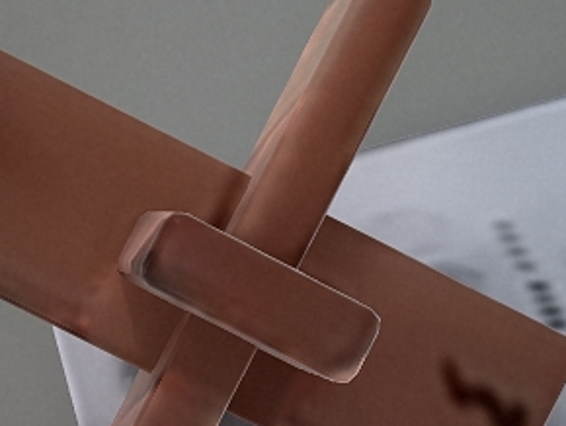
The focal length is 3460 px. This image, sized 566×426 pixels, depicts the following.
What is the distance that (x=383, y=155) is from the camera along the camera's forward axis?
517mm

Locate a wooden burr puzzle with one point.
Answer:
(155,225)

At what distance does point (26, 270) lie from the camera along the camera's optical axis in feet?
1.424

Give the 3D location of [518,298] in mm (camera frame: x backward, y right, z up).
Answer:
(-485, 33, -12)

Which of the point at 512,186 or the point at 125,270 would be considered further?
the point at 512,186

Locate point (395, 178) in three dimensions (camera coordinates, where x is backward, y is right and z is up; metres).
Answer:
(-0.512, 0.017, 0.005)

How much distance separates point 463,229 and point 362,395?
6.5 cm

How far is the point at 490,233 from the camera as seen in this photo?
0.498 meters

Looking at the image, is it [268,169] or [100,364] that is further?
[100,364]

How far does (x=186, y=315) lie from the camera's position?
431mm

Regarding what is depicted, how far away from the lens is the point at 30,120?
0.434 metres

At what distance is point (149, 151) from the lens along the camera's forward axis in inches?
17.17

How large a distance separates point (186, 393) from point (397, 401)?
3.0 centimetres

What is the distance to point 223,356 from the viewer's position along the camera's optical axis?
428 millimetres

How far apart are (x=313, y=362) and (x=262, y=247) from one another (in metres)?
0.032

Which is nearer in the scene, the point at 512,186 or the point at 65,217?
the point at 65,217

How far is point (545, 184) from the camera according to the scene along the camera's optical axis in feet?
1.657
